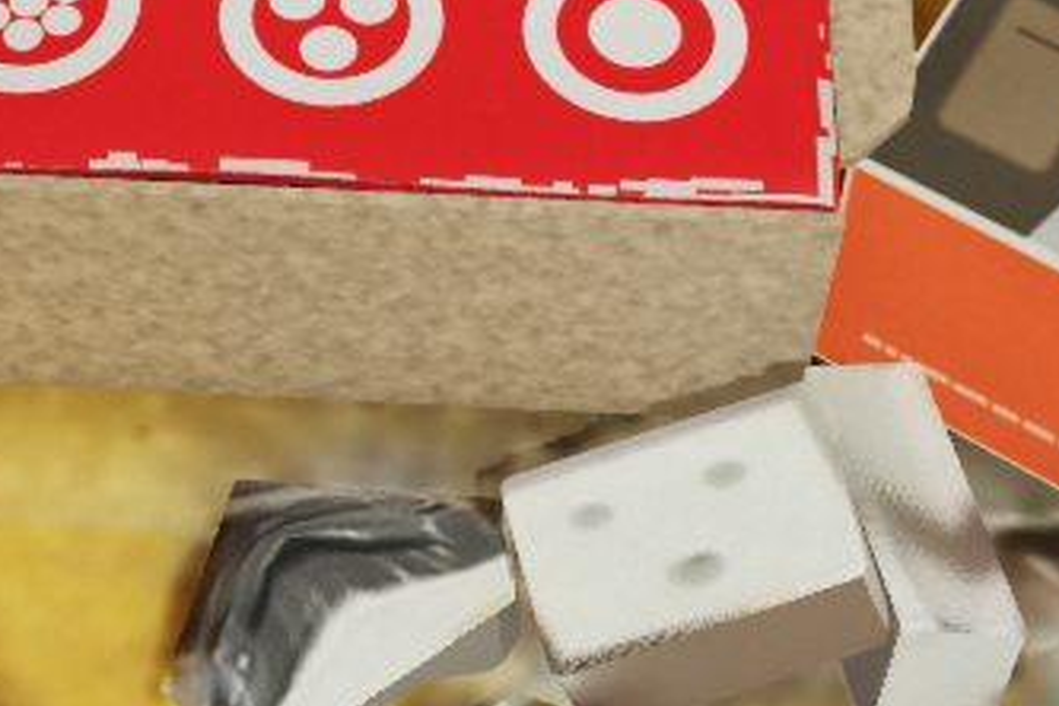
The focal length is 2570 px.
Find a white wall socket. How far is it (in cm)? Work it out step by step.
Position in the image: (911, 586)
Edge pixels: (556, 679), (982, 524)
Size in pixels = √((982 - 556)² + (679 - 524)²) = 453 px
True size ≈ 6.0 cm
Distance from the camera = focal length · true size / size in pixels = 2570 · 6.0 / 453 = 34.0 cm
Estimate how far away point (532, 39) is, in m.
0.370
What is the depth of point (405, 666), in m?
0.349
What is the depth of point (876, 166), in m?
0.361
